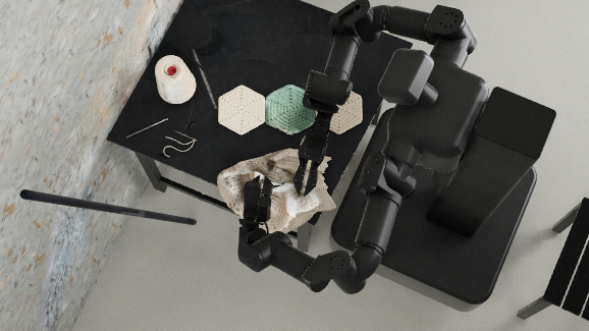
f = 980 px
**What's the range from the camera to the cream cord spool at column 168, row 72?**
10.1 ft

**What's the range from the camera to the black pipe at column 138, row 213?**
10.7 ft

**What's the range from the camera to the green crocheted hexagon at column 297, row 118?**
10.5 ft

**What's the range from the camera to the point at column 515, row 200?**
11.8 ft

